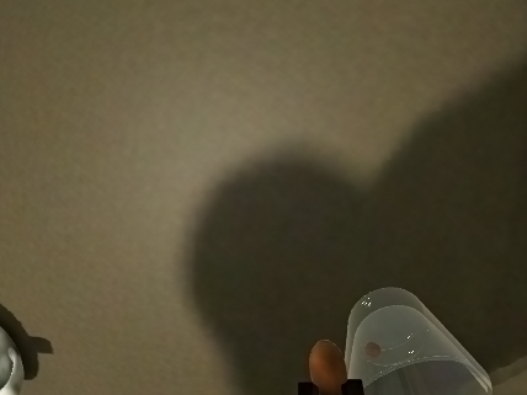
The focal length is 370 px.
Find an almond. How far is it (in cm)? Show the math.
Position in the image: (330, 366)
Opposite edges: (310, 372), (346, 372)
Size in the image = 346 - 310 = 36 px
Physical size ≈ 1.1 cm
Distance = focal length × physical size / size in the image = 370 × 1.1 / 36 = 11.3 cm
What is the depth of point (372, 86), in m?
0.17
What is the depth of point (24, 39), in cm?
14.7
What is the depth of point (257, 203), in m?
0.20
